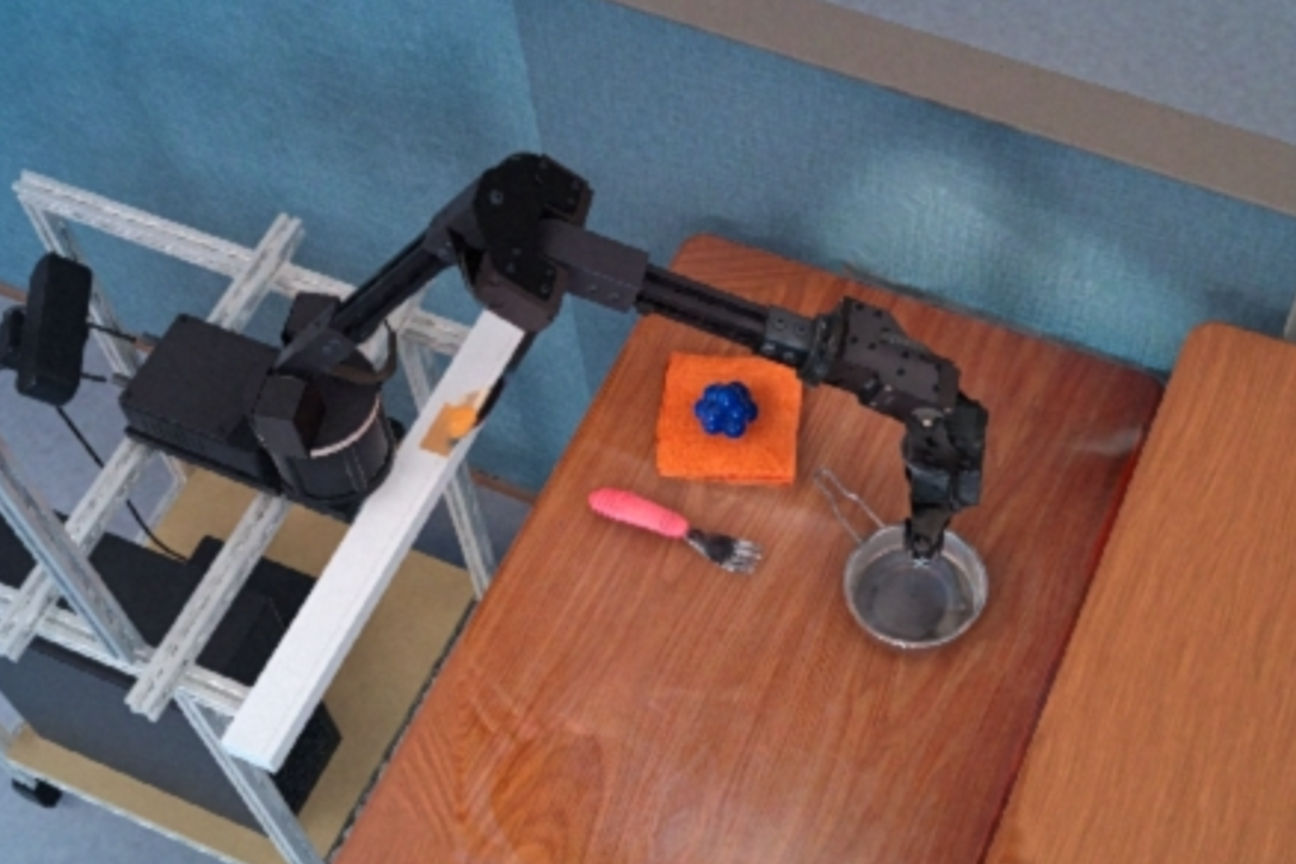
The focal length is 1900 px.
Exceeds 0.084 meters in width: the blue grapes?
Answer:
No
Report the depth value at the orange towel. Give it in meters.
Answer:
1.41 meters
